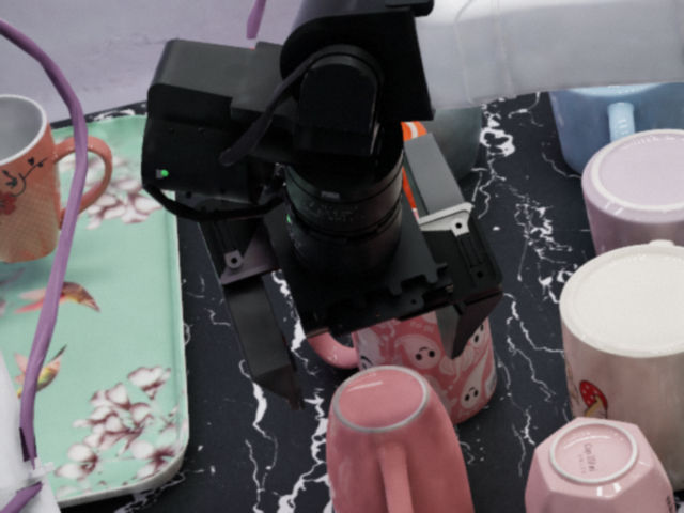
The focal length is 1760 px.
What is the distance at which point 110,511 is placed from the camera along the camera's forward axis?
1110mm

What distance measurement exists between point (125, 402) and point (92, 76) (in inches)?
16.07

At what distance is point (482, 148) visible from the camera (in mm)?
1355

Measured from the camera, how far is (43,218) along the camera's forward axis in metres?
1.246

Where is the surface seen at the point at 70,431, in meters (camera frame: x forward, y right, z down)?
(1.171, -0.181, 0.116)

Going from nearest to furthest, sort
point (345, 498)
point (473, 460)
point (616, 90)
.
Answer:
point (345, 498) → point (473, 460) → point (616, 90)

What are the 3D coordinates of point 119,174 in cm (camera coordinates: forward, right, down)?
(140.6, -17.8, -6.5)

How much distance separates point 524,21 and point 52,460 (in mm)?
542

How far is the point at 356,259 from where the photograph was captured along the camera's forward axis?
874mm

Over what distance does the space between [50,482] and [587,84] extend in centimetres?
52.6

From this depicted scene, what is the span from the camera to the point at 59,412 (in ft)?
3.898

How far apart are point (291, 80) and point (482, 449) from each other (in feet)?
1.324

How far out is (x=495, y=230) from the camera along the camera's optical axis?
1.271 meters

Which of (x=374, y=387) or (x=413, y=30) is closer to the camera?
(x=413, y=30)

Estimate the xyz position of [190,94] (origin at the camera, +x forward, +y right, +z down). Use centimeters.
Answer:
(80.7, -6.9, -7.4)

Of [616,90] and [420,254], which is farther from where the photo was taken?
[616,90]

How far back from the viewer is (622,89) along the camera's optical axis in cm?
123.6

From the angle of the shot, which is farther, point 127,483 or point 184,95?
point 127,483

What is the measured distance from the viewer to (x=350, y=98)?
75.7 cm

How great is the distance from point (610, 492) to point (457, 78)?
0.260 m

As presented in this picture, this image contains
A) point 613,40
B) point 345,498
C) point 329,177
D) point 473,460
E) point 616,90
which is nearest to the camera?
point 613,40

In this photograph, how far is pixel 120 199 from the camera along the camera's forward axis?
137.8cm
